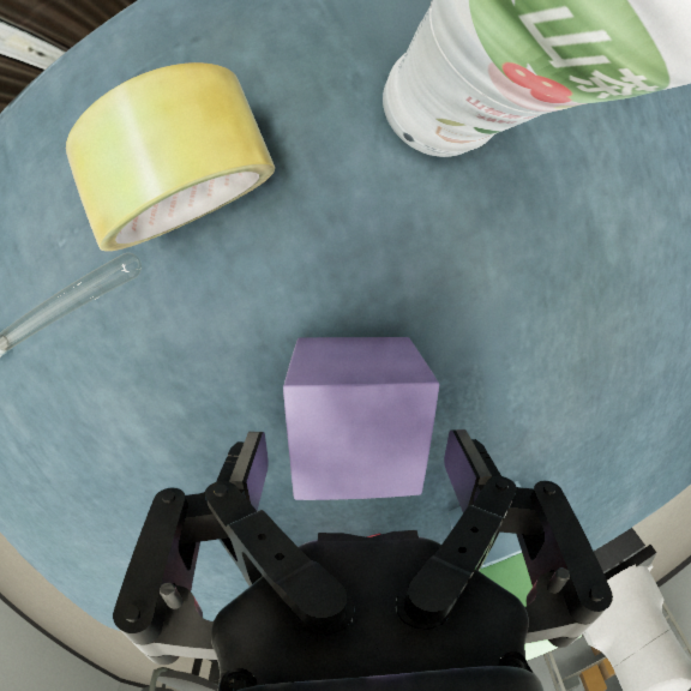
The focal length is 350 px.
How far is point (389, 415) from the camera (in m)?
0.156
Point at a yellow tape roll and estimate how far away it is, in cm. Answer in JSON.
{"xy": [156, 122], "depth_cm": 9.4}
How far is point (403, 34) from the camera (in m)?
0.147
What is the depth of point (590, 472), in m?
0.267
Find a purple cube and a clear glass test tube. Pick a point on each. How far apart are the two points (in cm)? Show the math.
Purple cube: pixel (358, 392), depth ≈ 15.1 cm
Clear glass test tube: pixel (36, 320), depth ≈ 18.9 cm
Gap in the image plane ≈ 23.3 cm
Depth gap = 18.9 - 15.1 = 3.8 cm
Straight-line distance = sqrt(gap in the image plane^2 + depth gap^2) = sqrt(23.3^2 + 3.8^2) = 23.6 cm
